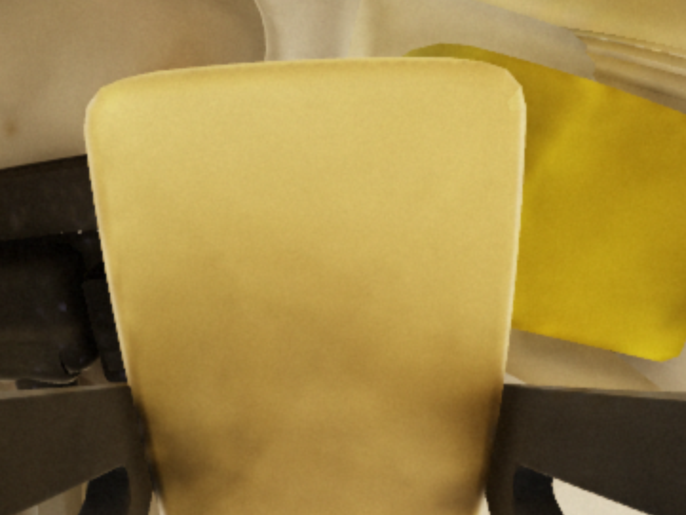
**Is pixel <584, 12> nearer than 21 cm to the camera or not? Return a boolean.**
true

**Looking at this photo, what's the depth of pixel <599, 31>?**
approx. 14.1 cm

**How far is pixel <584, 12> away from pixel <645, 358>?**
approx. 9.0 cm

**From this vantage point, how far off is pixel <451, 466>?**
approx. 7.7 cm

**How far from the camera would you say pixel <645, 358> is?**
approx. 14.9 cm

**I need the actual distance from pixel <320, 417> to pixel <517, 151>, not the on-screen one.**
approx. 3.9 cm

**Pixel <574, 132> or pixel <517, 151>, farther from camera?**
pixel <574, 132>

